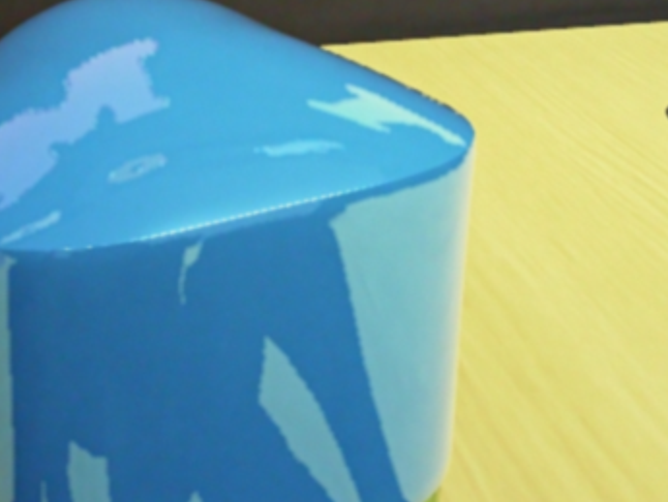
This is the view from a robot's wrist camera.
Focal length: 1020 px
Estimate the distance from the camera to the point at column 370, row 419.
(a) 0.206 meters (b) 0.119 meters (c) 0.357 meters (d) 0.069 meters
-> (d) 0.069 meters
Which one is farther, camera-wise: the point at column 572, row 179 or the point at column 585, row 318?
(a) the point at column 572, row 179 (b) the point at column 585, row 318
-> (a) the point at column 572, row 179
What is the distance between the point at column 620, row 138 and the point at column 128, row 37, measured point to point?
(a) 0.797 meters (b) 0.190 meters (c) 0.389 meters
-> (c) 0.389 meters
Checking: how far is the point at column 558, row 415 from the point at column 572, row 179?
(a) 0.152 meters (b) 0.081 meters (c) 0.528 meters (d) 0.283 meters
-> (a) 0.152 meters
how much farther is the point at column 620, row 138 compared to the point at column 558, row 415
(a) 0.168 meters (b) 0.086 meters (c) 0.044 meters
-> (a) 0.168 meters
What's the camera depth reading for the point at column 128, row 37?
(a) 0.069 meters (b) 0.206 meters (c) 0.119 meters (d) 0.356 meters
-> (a) 0.069 meters
